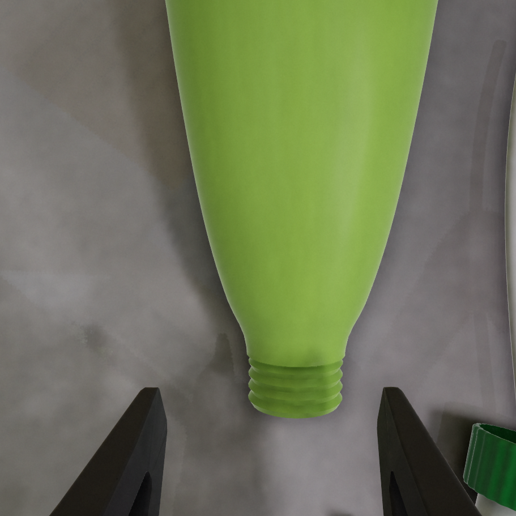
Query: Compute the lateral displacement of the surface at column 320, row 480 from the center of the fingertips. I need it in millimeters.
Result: right: 13mm
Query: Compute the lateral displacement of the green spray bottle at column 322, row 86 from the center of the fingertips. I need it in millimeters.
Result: right: 10mm
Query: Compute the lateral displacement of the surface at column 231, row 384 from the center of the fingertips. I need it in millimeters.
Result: left: 13mm
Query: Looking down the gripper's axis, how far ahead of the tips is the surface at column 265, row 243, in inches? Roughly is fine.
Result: 1in
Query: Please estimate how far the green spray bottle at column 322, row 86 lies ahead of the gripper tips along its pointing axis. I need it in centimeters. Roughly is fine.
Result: 4cm
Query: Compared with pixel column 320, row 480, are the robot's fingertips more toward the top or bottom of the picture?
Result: top
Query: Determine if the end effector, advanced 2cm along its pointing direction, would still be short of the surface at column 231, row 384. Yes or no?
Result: yes
